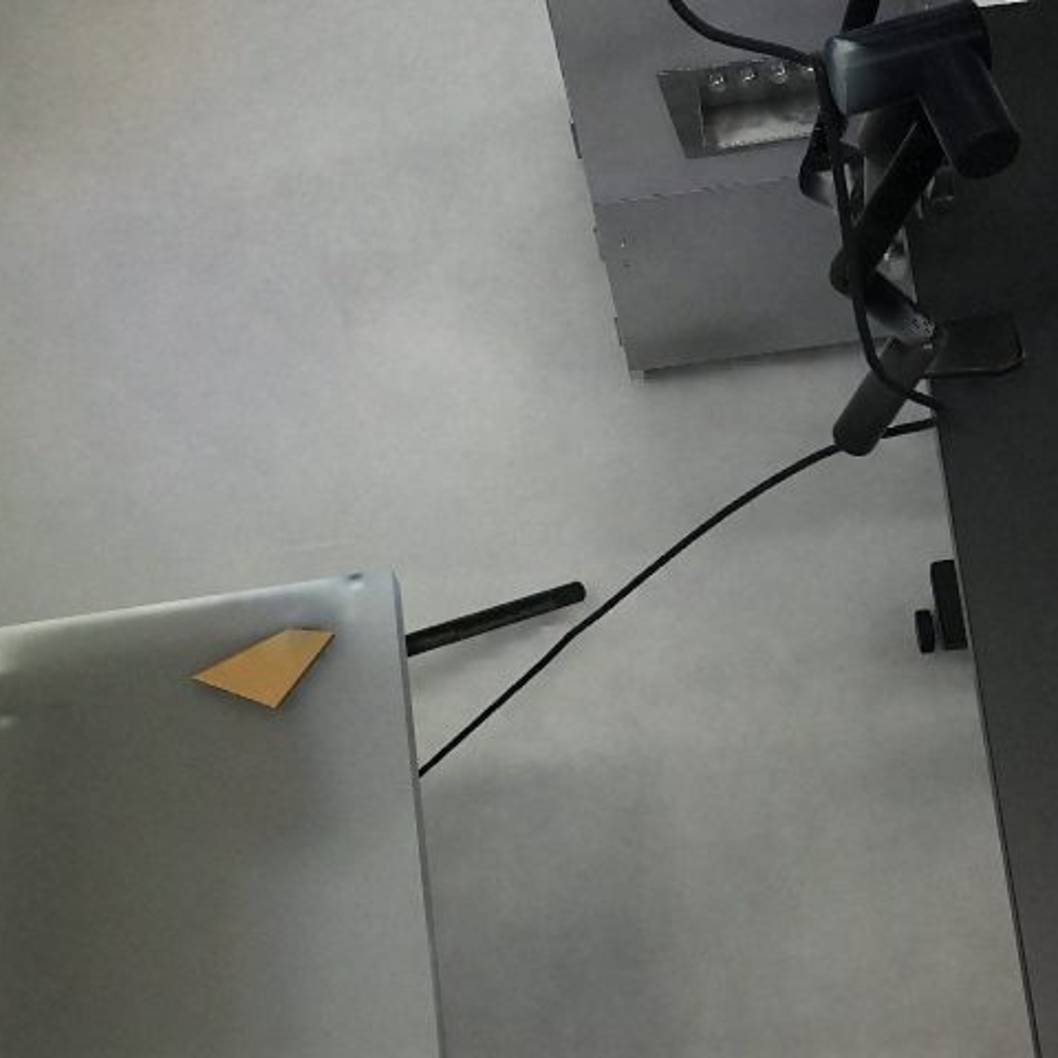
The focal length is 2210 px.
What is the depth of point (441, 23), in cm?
202.6
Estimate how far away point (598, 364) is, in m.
1.90
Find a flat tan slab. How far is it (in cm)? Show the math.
Pixel: (252, 668)
Edges: (258, 645), (285, 700)
Size in the image = √((285 - 258)² + (700 - 645)²) = 61 px
Physical size ≈ 3.2 cm
Distance from the camera = focal length × physical size / size in the image = 2210 × 3.2 / 61 = 115.9 cm
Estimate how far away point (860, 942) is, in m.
1.73
